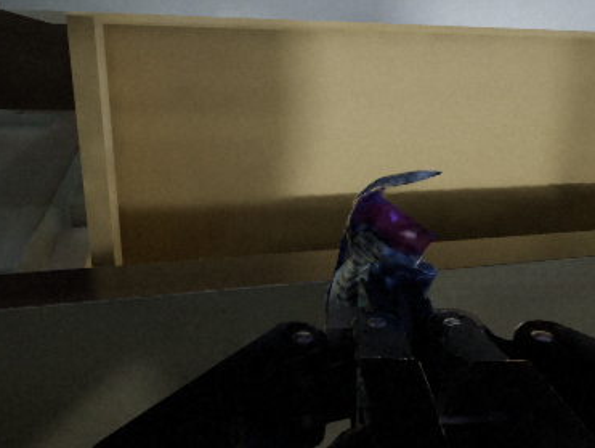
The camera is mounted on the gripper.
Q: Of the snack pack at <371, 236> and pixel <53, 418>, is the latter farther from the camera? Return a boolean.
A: true
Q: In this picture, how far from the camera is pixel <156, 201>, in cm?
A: Looks like 39.2 cm.
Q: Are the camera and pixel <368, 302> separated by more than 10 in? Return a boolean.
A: false
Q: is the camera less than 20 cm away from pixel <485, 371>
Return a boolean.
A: true
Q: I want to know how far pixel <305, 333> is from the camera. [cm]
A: That's 11.9 cm.
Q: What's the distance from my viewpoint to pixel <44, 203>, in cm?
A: 36.4 cm from the camera.
